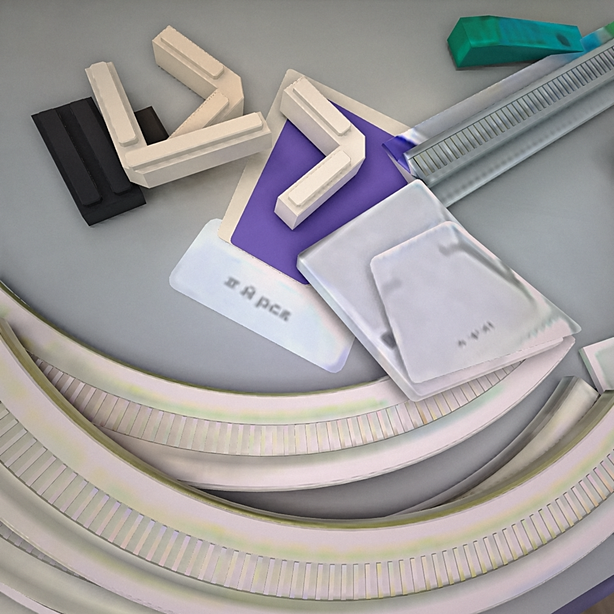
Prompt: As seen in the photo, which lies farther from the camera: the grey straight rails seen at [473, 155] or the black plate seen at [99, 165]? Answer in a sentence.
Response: Checking the grey straight rails seen at [473, 155] against the black plate seen at [99, 165], the farther from the camera turns out to be the grey straight rails.

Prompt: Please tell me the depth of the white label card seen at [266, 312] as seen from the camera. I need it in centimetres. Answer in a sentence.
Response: The white label card seen at [266, 312] is at a depth of 12 centimetres.

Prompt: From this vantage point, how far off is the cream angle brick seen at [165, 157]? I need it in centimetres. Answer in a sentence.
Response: The estimated depth of the cream angle brick seen at [165, 157] from the camera is 11 centimetres.

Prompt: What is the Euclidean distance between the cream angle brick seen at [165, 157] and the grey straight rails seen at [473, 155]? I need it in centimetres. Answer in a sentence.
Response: The actual distance between the cream angle brick seen at [165, 157] and the grey straight rails seen at [473, 155] is close to 10 centimetres.

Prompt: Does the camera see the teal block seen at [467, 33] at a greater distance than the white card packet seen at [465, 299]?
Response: yes

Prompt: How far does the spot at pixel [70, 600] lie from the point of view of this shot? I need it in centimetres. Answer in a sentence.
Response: Looking through the camera, the spot at pixel [70, 600] is about 10 centimetres away.

